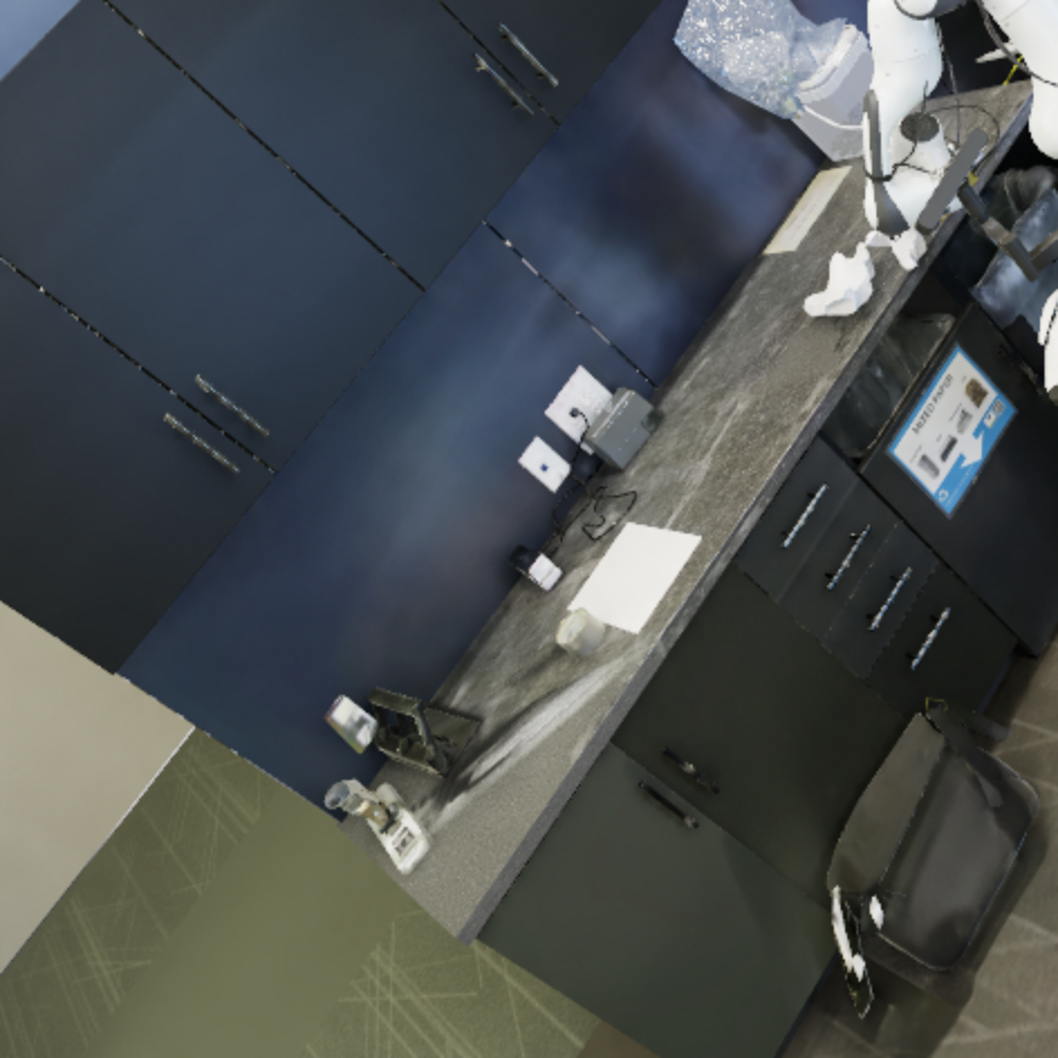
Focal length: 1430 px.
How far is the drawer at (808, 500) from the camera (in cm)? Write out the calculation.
Physical span ≈ 30.2 cm
Endpoints: (754, 582), (838, 456)
Span in pixels = √((838 - 754)² + (582 - 456)²) = 151 px
Distance from the camera = focal length · physical span / span in pixels = 1430 · 30.2 / 151 = 286.0 cm
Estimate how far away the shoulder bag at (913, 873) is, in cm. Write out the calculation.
Physical span ≈ 60.6 cm
Endpoints: (852, 997), (991, 719)
Span in pixels = √((991 - 852)² + (997 - 719)²) = 311 px
Distance from the camera = focal length · physical span / span in pixels = 1430 · 60.6 / 311 = 278.6 cm
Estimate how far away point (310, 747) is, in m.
2.916
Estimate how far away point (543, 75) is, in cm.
273.3
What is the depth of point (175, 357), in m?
2.433
